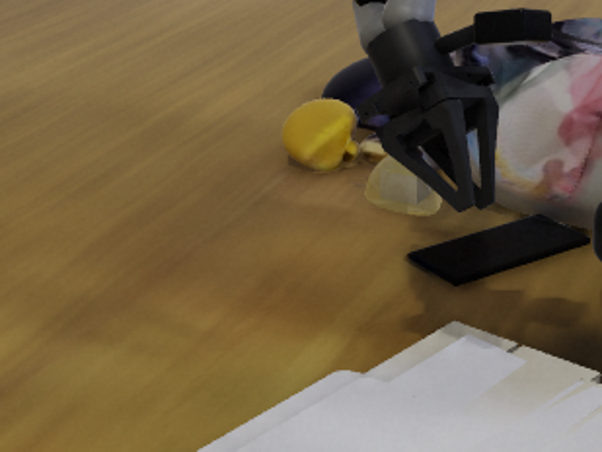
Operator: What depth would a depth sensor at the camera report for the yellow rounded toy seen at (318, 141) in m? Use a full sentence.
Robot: The distance from the camera to the yellow rounded toy seen at (318, 141) is 1.46 m.
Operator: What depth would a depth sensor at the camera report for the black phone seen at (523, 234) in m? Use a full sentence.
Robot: From the viewpoint of this photo, the black phone seen at (523, 234) is 1.26 m away.
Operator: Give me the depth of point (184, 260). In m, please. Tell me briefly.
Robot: The camera's distance to point (184, 260) comes out to 1.26 m.
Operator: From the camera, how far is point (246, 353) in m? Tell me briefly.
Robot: Point (246, 353) appears at a camera distance of 1.07 m.
